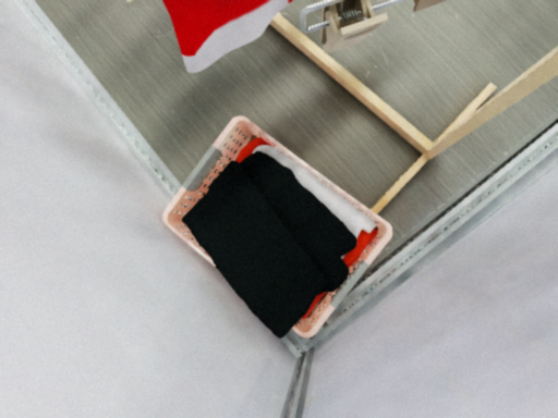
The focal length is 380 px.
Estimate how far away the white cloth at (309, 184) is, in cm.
59.1
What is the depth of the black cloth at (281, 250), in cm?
58.1
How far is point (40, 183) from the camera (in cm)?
39.8
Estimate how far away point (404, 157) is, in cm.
62.6
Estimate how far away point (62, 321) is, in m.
0.292
